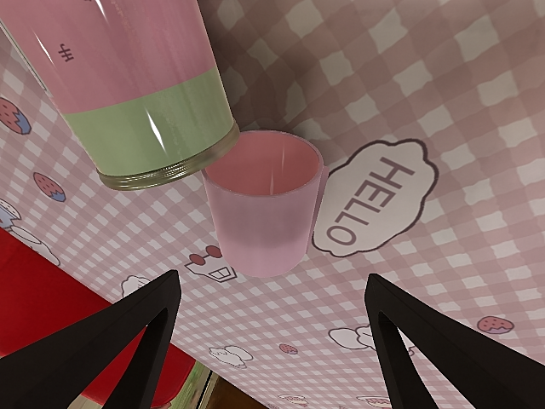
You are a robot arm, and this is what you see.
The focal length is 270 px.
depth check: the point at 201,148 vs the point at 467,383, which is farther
The point at 201,148
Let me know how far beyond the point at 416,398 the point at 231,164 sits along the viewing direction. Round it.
Around 8 cm
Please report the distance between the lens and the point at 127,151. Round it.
Around 10 cm
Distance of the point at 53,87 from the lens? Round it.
Around 9 cm
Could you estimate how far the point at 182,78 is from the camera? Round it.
Around 10 cm
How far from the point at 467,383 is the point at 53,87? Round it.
Around 14 cm
